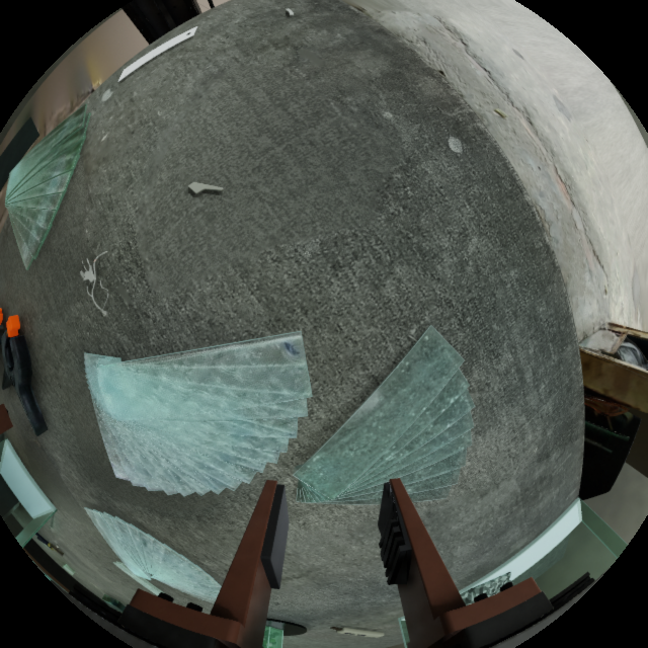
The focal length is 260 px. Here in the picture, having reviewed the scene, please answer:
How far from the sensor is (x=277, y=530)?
0.214 ft

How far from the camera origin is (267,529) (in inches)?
2.46

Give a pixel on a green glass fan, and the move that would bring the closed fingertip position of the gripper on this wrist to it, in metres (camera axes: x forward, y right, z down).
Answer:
[406, 437], offset (0.082, 0.056, 0.009)

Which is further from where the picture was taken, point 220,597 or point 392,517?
point 392,517

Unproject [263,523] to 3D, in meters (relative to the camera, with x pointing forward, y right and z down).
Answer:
(0.064, -0.019, 0.064)

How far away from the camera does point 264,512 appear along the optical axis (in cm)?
6.9

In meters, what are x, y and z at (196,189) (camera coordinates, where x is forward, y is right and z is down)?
(0.148, -0.088, -0.093)

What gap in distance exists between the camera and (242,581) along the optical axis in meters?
0.04

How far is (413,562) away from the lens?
0.05 metres

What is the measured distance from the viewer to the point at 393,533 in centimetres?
6.1

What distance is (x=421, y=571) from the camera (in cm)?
4.3

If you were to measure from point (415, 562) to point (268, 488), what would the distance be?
2.27 inches

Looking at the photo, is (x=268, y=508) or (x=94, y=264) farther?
(x=94, y=264)

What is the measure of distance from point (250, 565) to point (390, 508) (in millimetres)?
51

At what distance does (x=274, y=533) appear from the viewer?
0.06 meters

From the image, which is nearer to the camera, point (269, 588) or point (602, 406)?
point (269, 588)

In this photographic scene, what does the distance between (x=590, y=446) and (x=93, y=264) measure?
191.9 centimetres
